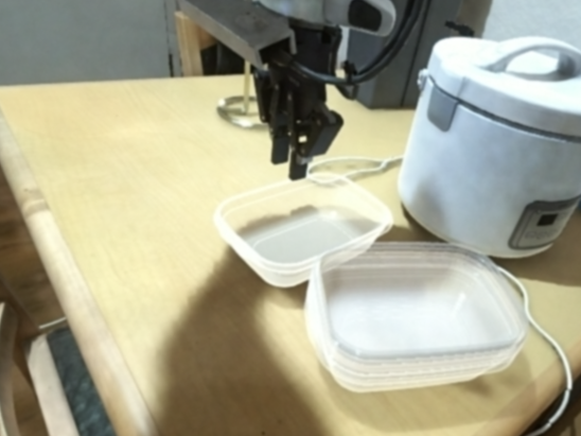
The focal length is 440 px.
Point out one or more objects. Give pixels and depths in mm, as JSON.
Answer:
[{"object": "white rice cooker", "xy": [523, 162], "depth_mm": 464}, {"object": "plastic container", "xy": [401, 291], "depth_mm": 472}]

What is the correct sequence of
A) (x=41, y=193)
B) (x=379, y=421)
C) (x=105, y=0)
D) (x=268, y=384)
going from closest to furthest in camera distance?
(x=379, y=421)
(x=268, y=384)
(x=41, y=193)
(x=105, y=0)

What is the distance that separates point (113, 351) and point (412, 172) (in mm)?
408

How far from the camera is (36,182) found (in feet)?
2.111

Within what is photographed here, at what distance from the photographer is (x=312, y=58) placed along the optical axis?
441mm

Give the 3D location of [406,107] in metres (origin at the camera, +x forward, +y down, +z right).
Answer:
(1.022, -0.260, 0.283)

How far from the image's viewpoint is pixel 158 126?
2.639 feet

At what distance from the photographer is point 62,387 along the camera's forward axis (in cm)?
74.6

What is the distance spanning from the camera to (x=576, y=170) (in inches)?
18.34

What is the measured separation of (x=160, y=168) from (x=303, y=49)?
0.341 m

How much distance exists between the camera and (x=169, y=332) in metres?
0.456

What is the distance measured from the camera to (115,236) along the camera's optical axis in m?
0.569

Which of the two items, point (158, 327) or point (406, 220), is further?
point (406, 220)

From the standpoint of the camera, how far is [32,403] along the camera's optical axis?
1.228 metres

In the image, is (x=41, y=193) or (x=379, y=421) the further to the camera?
(x=41, y=193)

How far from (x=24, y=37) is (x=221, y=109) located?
1.640m

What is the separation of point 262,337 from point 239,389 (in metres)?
0.062

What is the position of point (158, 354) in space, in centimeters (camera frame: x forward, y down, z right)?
(43.4, 13.0, -11.6)
